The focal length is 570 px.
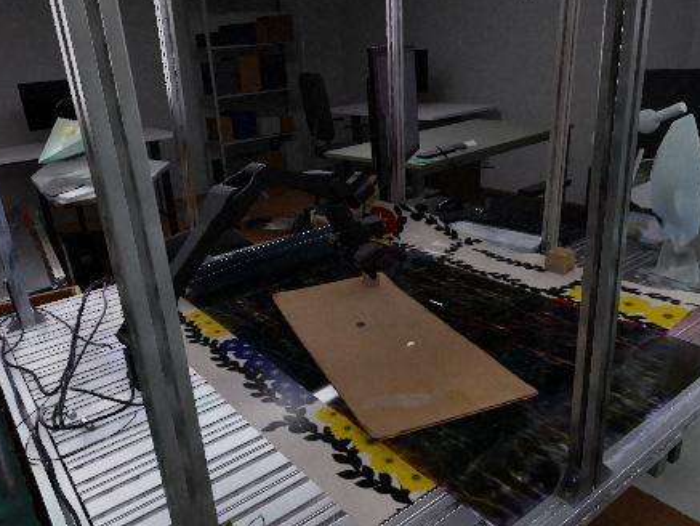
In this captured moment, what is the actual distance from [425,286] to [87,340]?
764 mm

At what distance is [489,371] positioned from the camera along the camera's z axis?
0.993 metres

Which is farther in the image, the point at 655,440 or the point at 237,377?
the point at 237,377

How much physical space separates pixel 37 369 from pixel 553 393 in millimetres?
959

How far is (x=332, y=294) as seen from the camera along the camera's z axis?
132.3 cm

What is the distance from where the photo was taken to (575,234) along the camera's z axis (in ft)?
5.281

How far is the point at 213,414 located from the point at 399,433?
0.306 meters

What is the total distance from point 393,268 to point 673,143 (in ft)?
2.174

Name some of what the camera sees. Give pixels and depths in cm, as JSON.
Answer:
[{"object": "brown cardboard sheet", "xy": [417, 361], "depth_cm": 103.2}, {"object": "patterned tablecloth", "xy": [375, 480], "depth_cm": 76.5}, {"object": "dark patterned mat", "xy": [486, 467], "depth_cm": 78.1}]

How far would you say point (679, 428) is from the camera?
869 mm

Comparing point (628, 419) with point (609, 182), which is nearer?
point (609, 182)

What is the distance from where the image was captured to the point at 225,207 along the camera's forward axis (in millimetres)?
1015

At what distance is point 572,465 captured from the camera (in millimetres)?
735

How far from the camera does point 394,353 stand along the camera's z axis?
3.483 feet

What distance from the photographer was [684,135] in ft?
3.983

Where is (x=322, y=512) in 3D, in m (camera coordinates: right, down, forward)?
(-0.036, 0.319, 0.719)

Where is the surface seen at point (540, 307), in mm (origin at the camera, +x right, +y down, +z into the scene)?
(400, 94, 1232)

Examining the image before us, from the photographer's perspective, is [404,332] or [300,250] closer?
[404,332]
